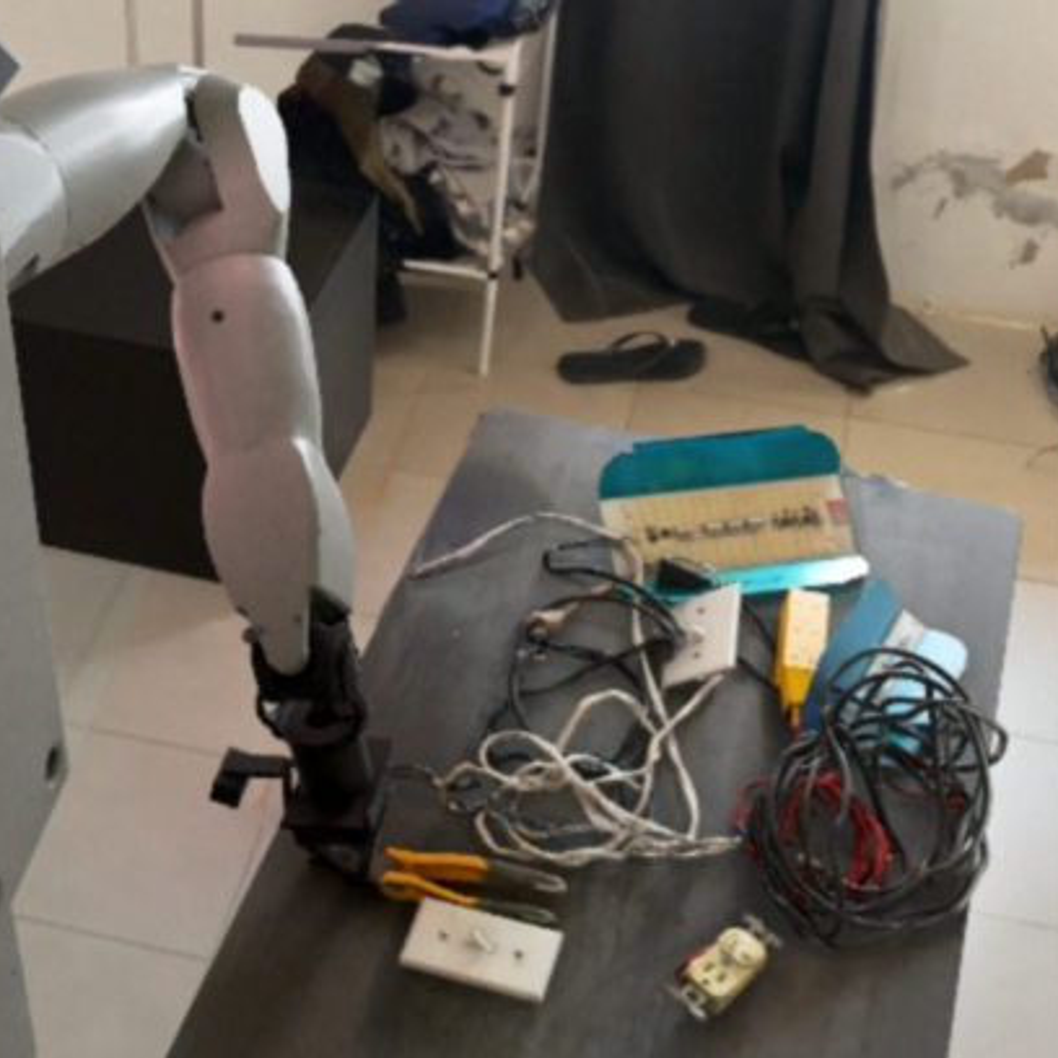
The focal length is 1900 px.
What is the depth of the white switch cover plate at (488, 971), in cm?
147.3
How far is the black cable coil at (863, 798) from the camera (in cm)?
151.5
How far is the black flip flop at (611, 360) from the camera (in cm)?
337.8
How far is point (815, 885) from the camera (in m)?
1.509
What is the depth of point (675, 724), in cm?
166.0
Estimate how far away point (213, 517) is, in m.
1.419
